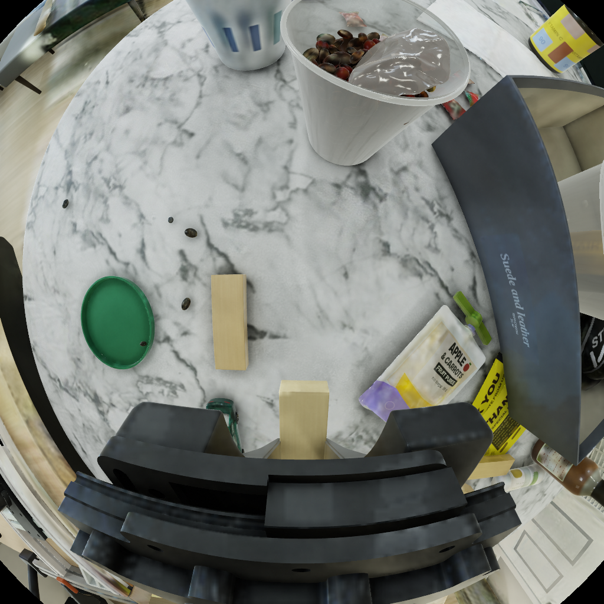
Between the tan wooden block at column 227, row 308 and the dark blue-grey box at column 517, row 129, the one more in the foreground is the dark blue-grey box.
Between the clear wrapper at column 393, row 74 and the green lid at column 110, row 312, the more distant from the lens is the green lid.
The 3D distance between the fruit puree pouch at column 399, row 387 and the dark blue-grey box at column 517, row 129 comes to 8.0 inches.
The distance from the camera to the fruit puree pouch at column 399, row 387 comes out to 7.9 inches.
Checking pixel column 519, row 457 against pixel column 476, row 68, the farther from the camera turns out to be pixel column 519, row 457.
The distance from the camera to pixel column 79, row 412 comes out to 8.8 inches.
